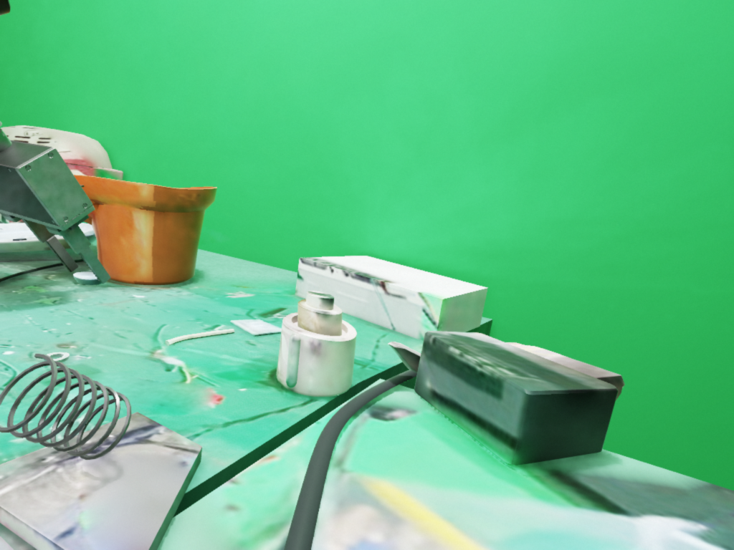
The depth of the white stepped cylinder seen at (313, 364) minus the depth of the metal plate seen at (141, 483) comes out to 14.1 cm.
As far as I can tell, the white flat rectangle seen at (261, 326) is 53.6 cm from the camera.
Measured from the camera, the farther of the white box seen at (374, 285) and the spot at pixel (391, 355) is the white box seen at (374, 285).
Between the white box seen at (374, 285) and the spot at pixel (79, 189), the distance is 36.2 cm.
The segment joining the white flat rectangle seen at (261, 326) and the white stepped cylinder seen at (313, 364) has a length of 17.2 cm.
The distance from the camera to the spot at pixel (520, 64) is 68.2 cm.
